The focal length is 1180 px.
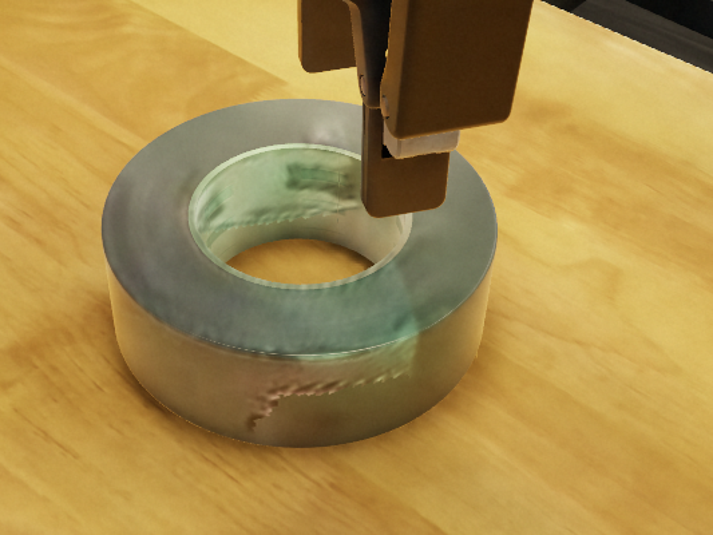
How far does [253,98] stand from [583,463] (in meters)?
0.243

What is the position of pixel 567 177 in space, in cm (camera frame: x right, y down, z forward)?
(9.2, -3.9, 51.5)

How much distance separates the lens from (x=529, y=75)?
0.572m

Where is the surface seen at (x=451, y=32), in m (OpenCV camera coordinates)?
(0.019, -0.047, 0.238)

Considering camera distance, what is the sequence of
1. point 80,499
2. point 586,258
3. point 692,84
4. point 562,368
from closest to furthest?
point 80,499 < point 562,368 < point 586,258 < point 692,84

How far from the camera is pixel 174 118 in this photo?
1.758 feet

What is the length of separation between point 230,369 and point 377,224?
0.341 feet

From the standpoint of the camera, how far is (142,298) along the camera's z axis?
1.261ft

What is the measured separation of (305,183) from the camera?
458 mm

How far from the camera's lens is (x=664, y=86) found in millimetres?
569

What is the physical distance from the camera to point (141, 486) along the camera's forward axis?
38.7cm

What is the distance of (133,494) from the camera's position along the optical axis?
38.5cm

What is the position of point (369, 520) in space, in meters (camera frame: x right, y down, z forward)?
(0.004, 0.082, 0.381)

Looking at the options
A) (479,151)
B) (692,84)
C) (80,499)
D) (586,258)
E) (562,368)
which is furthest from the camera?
(692,84)

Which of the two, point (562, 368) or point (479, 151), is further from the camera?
point (479, 151)

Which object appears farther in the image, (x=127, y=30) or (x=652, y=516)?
(x=127, y=30)

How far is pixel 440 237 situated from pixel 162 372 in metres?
0.107

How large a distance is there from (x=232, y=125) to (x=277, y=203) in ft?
0.117

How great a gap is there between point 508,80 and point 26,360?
0.794 ft

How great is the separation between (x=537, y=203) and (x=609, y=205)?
0.101ft

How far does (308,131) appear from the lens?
1.489ft

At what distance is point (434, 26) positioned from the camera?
9.25 inches

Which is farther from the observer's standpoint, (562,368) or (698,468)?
(562,368)
